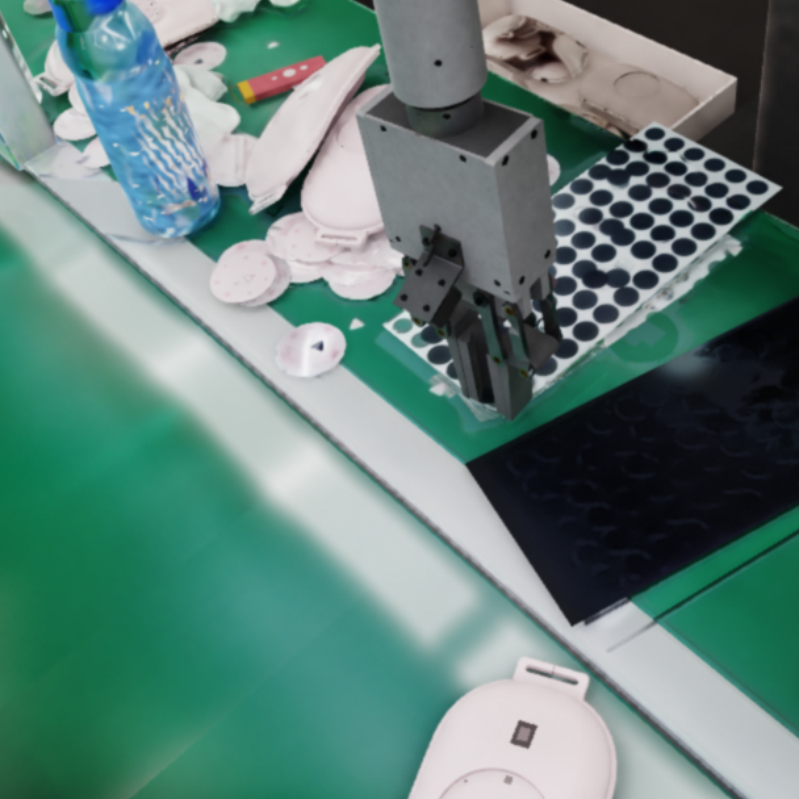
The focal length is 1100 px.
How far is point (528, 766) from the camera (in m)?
0.54
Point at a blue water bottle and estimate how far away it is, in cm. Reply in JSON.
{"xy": [168, 178], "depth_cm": 81.7}
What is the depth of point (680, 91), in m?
1.40
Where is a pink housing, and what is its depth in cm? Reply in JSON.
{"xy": [539, 783], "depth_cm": 52.8}
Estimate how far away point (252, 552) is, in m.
0.67
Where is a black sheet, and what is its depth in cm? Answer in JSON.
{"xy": [674, 481], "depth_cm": 65.5}
